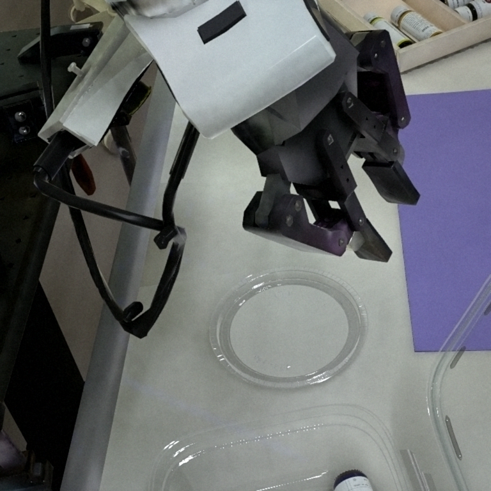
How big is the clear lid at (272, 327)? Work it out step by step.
Real span ≈ 12.4 cm
Edge pixels: (209, 327), (368, 327)
Span in pixels = 368 - 209 = 159 px
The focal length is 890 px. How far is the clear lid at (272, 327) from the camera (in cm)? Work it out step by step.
Depth = focal length * real span / span in pixels = 890 * 12.4 / 159 = 69.4 cm
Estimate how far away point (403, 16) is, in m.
0.962
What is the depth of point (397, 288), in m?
0.721
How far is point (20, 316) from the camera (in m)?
0.736
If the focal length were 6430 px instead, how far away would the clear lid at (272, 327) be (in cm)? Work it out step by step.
Depth = focal length * real span / span in pixels = 6430 * 12.4 / 159 = 501.5 cm
